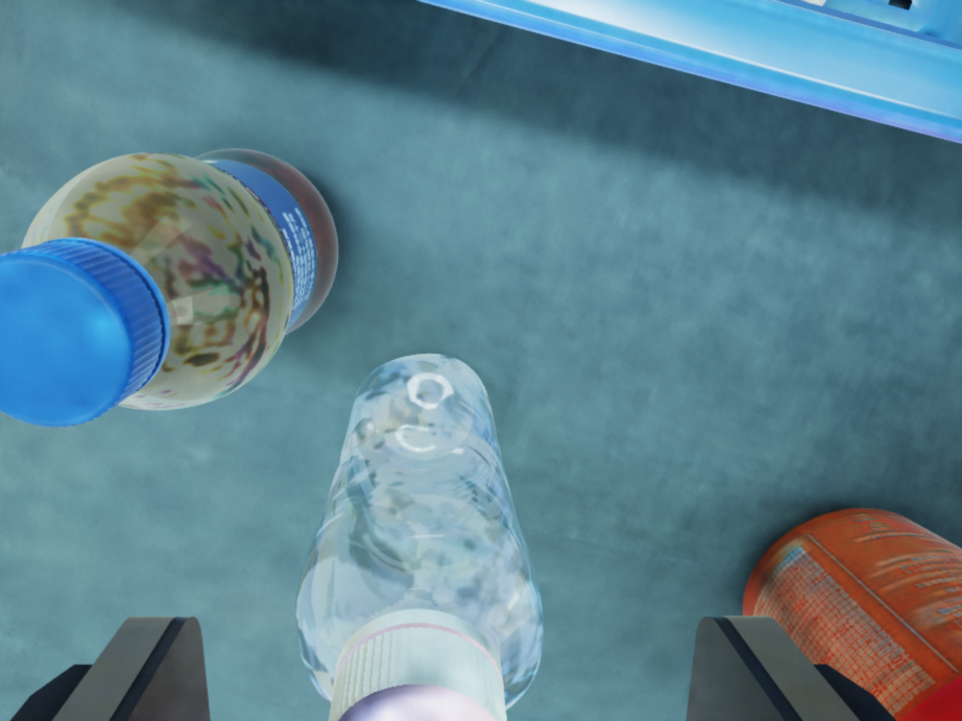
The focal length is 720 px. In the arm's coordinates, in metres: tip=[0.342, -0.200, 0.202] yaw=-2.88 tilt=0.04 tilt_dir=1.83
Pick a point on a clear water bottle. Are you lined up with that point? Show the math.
Clear water bottle: at (402, 525)
Spot straight below the gripper: (434, 321)
Offset right in the image ≈ -0.007 m
Offset up in the image ≈ -0.012 m
Image right, in the arm's axes = (cos(yaw), sin(yaw)) = (cos(-2.88), sin(-2.88)) = (-0.966, -0.259)
Image up, in the arm's axes = (-sin(yaw), cos(yaw)) = (0.259, -0.966)
Move = offset right × image right + offset up × image up = -0.007 × (-0.966, -0.259) + (-0.012) × (0.259, -0.966) = (0.004, 0.013) m
Goal = tip + move = (0.342, -0.200) + (0.004, 0.013) = (0.346, -0.187) m
Length of the move = √(0.004² + 0.013²) = 0.014 m
Lined up (within 0.02 m)? 0.014 < 0.02, so yes
